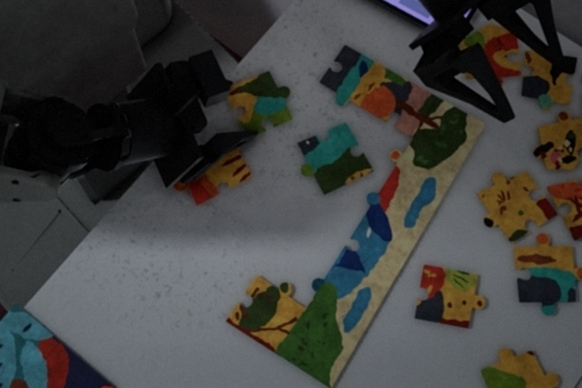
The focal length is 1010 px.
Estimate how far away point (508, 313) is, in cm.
95.6
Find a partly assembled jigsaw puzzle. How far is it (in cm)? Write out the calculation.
Location: (405, 100)
Opposite edges: (368, 85), (434, 122)
Size in the image = √((434 - 368)² + (122 - 85)²) = 76 px
Actual size ≈ 7.8 cm
Depth = focal length × actual size / size in the image = 1010 × 7.8 / 76 = 103.7 cm
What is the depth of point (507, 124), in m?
1.030
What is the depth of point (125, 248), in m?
0.973
